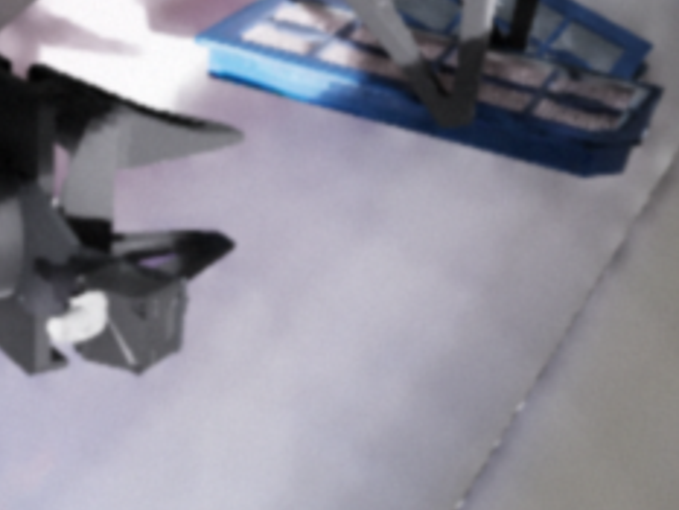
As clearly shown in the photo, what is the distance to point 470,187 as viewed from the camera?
24.84 inches

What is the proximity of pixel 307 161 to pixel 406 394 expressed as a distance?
0.155 metres

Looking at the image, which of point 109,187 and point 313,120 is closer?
point 109,187

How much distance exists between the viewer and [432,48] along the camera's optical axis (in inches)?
21.55

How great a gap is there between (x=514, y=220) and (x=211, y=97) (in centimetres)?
19.0

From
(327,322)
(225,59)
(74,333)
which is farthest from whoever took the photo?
(327,322)

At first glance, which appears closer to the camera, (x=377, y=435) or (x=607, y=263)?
(x=377, y=435)

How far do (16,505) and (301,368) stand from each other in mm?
150

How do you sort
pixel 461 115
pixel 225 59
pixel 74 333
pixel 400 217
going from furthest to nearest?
pixel 400 217
pixel 225 59
pixel 461 115
pixel 74 333

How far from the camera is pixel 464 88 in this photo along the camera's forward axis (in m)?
0.468

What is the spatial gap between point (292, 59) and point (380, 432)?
0.185m

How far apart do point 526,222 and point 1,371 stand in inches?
11.39

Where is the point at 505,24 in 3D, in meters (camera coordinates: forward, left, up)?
(0.652, -0.098, 0.134)

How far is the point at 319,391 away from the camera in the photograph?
0.556 metres

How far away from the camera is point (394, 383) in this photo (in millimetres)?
560

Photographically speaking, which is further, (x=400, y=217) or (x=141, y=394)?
(x=400, y=217)

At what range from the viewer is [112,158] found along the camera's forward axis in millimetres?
385

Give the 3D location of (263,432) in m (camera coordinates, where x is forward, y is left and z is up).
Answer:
(0.542, 0.037, -0.088)

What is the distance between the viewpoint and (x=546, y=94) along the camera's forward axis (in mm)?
505

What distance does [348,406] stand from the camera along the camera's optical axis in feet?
1.811

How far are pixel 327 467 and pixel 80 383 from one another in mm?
130

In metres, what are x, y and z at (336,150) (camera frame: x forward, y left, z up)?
(0.640, 0.001, 0.059)

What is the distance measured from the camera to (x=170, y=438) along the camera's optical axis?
1.765 feet
